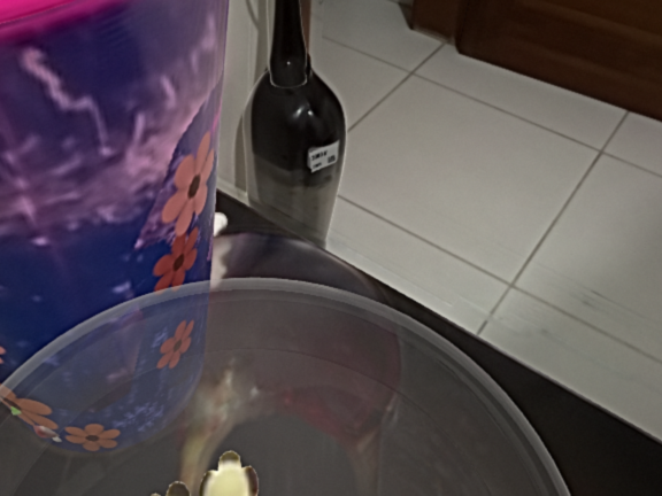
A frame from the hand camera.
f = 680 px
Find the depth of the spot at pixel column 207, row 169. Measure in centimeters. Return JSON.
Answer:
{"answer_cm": 13.3}
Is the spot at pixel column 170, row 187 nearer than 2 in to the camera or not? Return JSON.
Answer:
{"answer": false}
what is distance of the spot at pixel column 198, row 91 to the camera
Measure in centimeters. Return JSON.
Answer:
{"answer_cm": 11.2}
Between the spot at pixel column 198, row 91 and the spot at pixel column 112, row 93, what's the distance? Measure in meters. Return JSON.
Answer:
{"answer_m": 0.022}
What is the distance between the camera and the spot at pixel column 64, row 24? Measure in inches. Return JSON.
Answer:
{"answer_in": 3.1}
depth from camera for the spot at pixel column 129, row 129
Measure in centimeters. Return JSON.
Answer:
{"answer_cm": 10.0}
